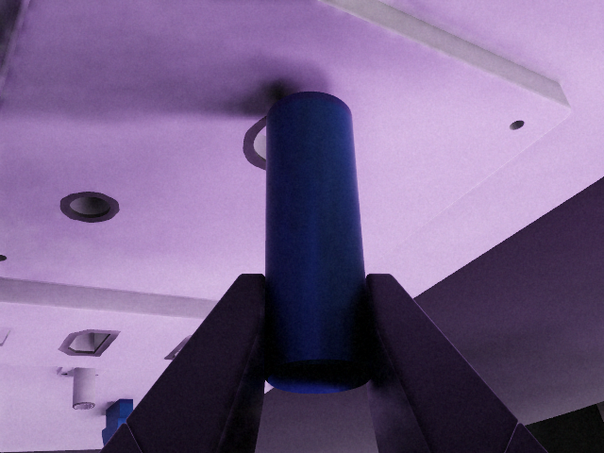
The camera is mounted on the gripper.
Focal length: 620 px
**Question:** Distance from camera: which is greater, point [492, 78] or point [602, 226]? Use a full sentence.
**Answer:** Of the two, point [492, 78] and point [602, 226], the farther is point [602, 226].

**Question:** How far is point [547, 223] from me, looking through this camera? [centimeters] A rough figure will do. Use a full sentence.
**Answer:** From the viewpoint of this photo, point [547, 223] is 21 centimetres away.

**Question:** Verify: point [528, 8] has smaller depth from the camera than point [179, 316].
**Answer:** yes

